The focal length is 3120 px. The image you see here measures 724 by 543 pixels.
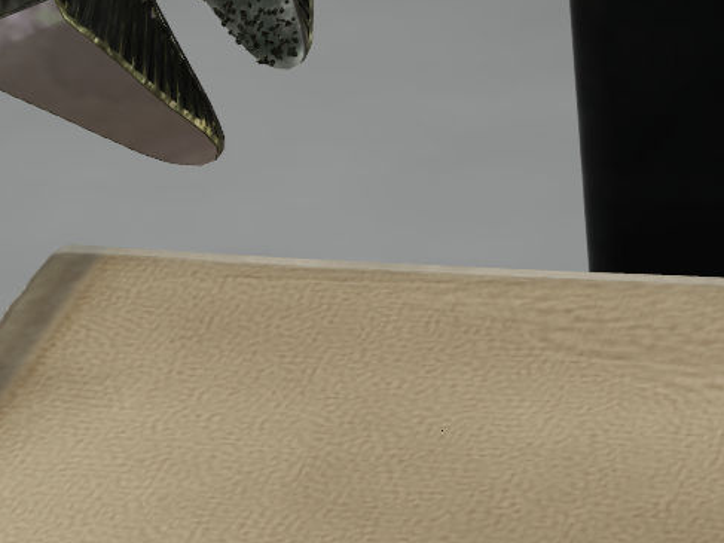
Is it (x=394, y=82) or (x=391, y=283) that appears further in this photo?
(x=394, y=82)

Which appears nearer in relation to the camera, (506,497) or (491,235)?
(506,497)

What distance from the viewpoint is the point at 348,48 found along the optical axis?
253.5 cm

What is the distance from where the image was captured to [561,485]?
52.5 centimetres

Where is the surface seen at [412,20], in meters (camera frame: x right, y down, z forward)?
(0.042, -0.207, 2.570)

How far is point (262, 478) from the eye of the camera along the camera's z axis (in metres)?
0.538

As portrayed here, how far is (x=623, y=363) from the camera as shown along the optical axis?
21.91 inches

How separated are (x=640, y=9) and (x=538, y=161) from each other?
53.49 inches

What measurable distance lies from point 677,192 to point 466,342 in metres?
0.444

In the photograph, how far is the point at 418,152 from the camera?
2363 mm

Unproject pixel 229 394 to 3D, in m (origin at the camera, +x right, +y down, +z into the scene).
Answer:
(-0.024, 0.022, 0.563)

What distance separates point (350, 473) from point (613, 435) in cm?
4.6

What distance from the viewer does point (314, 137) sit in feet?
7.880

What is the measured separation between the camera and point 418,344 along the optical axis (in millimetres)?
570

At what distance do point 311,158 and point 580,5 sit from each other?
4.576 feet

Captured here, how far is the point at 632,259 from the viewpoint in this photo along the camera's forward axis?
40.13 inches

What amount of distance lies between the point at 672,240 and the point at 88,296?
445 mm

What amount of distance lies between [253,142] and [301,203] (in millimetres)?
113

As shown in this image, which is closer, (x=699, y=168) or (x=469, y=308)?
(x=469, y=308)

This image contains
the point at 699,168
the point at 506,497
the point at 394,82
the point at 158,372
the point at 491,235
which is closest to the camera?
the point at 506,497

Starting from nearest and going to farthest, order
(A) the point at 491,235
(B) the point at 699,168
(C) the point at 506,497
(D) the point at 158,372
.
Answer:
(C) the point at 506,497, (D) the point at 158,372, (B) the point at 699,168, (A) the point at 491,235

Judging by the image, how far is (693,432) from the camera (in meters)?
0.536

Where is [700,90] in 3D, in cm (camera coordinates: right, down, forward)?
(10.7, -5.7, 98.3)
